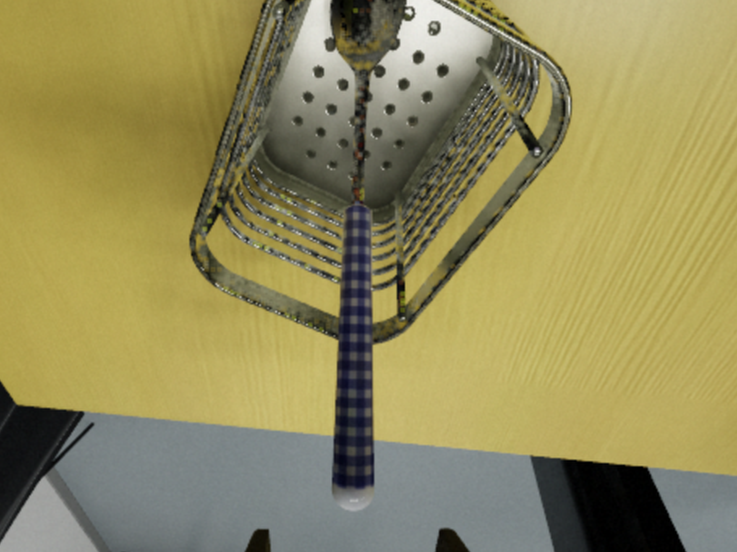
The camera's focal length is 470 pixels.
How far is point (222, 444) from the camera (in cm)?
170.2
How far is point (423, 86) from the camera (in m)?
0.191
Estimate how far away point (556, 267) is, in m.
0.251
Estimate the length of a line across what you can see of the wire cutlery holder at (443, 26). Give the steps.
Physical span ≈ 7.6 cm
Opposite edges: (239, 76), (494, 227)
Span in the image = √((494 − 239)² + (227 − 76)²) = 296 px
